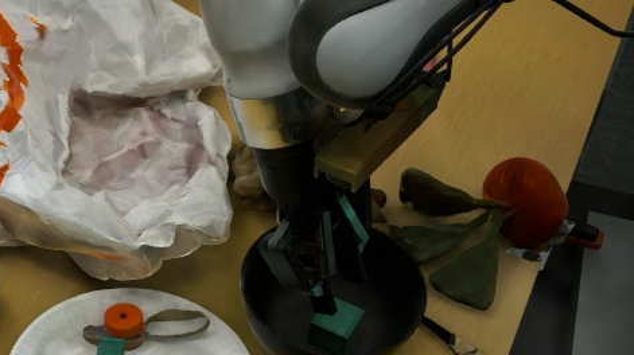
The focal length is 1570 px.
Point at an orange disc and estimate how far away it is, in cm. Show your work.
Location: (127, 326)
Edge pixels: (103, 320), (143, 320)
Size in pixels = 143 - 103 = 40 px
Real size ≈ 3.6 cm
Distance = focal length × real size / size in pixels = 1570 × 3.6 / 40 = 141.3 cm
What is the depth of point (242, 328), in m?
1.46
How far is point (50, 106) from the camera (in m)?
1.50
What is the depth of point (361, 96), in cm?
114.8
